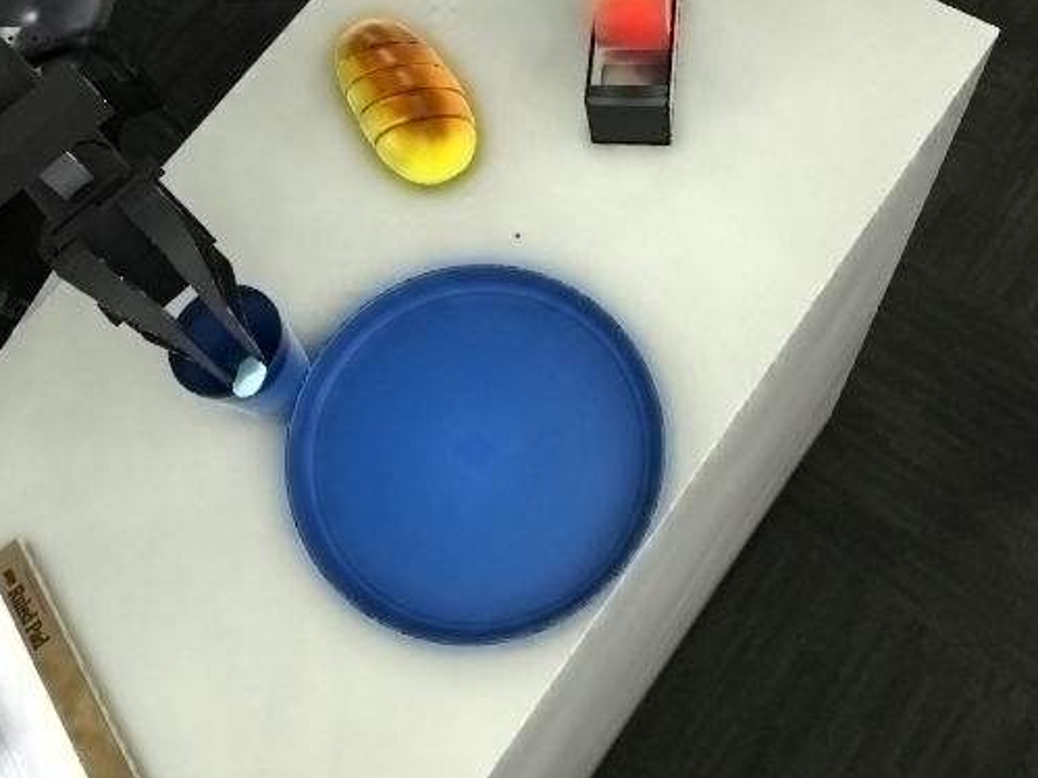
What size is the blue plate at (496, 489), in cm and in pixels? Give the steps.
Real size ≈ 24.6 cm
Edge pixels: (338, 592), (612, 318)
Apparent size = sqrt((612 - 338)^2 + (592 - 318)^2) = 387 px
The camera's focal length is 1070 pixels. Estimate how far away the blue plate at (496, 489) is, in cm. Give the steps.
Depth = focal length * real size / apparent size = 1070 * 24.6 / 387 = 68.0 cm
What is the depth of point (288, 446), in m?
0.70
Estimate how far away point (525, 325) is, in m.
0.72
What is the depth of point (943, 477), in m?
1.64
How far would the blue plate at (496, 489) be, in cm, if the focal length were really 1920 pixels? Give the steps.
Depth = focal length * real size / apparent size = 1920 * 24.6 / 387 = 122.0 cm
